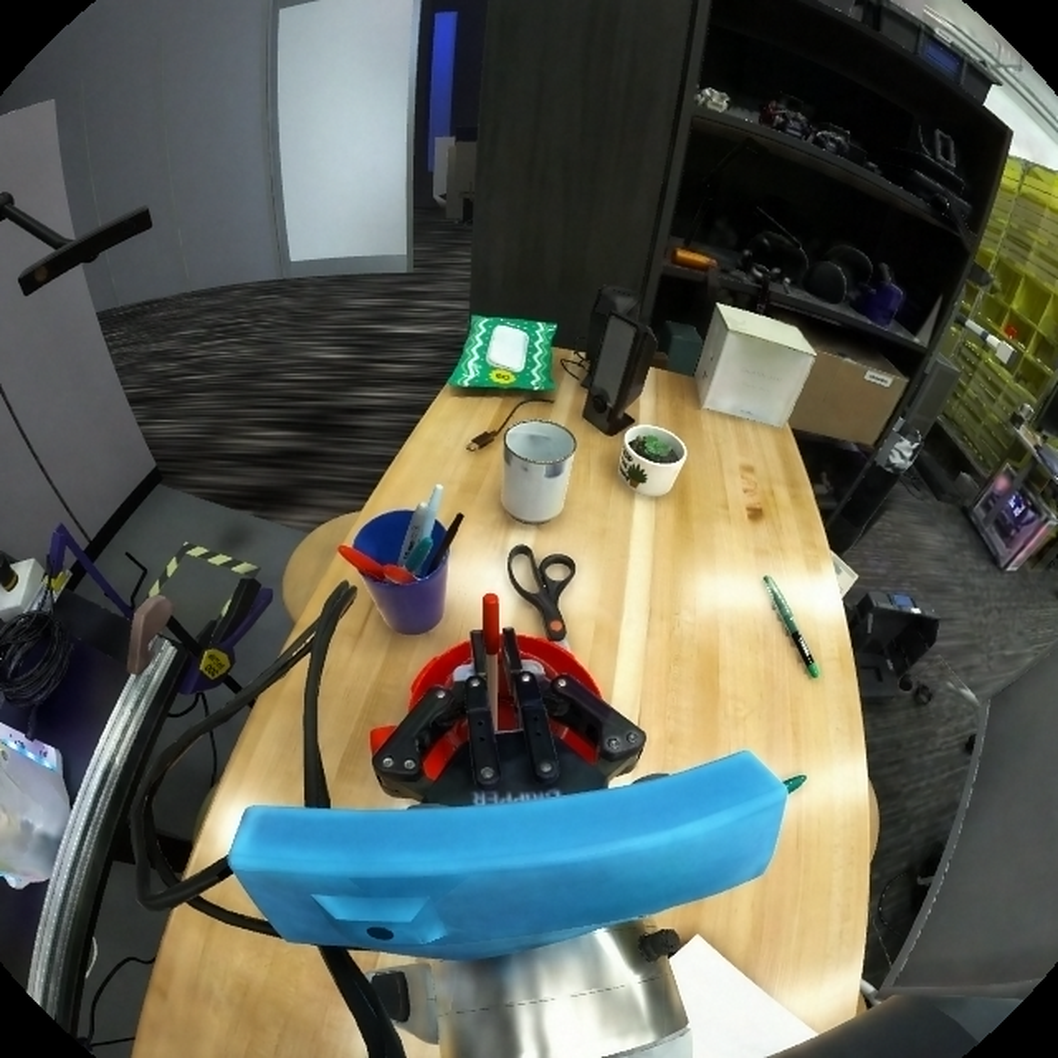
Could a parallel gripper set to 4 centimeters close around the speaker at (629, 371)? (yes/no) No.
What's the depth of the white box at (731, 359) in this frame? 66 centimeters.
